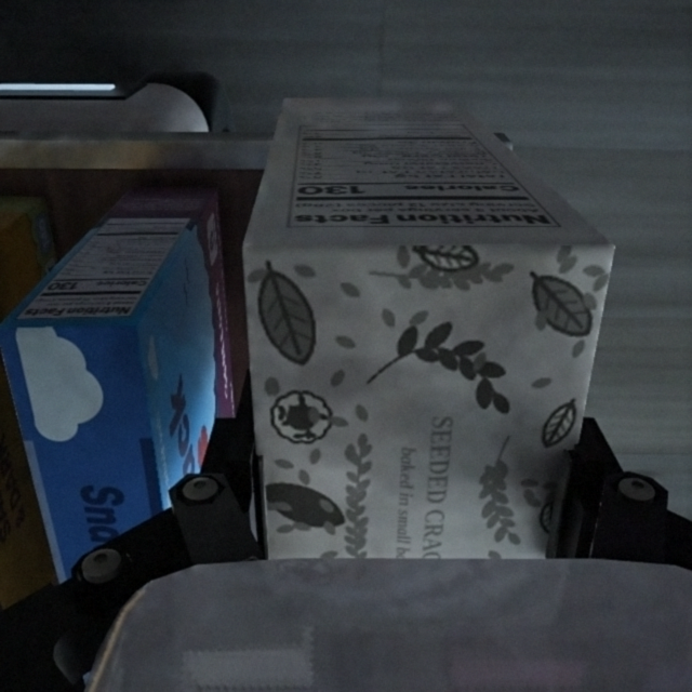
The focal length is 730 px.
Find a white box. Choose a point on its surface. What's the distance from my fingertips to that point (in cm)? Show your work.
Where the fingertips would meet: pixel (399, 407), depth ≈ 19.1 cm
White box: pixel (454, 393), depth ≈ 14.2 cm
Ahead = object depth − fingertip depth = 14.2 − 19.1 = -4.9 cm
Right of the fingertips ≈ 0.7 cm
Down from the fingertips ≈ -0.7 cm
Distance = √(ahead² + right² + down²) = √((-4.9)² + 0.7² + (-0.7)²) = 5.0 cm
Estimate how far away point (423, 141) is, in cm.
20.8
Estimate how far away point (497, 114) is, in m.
0.695
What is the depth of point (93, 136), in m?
0.307
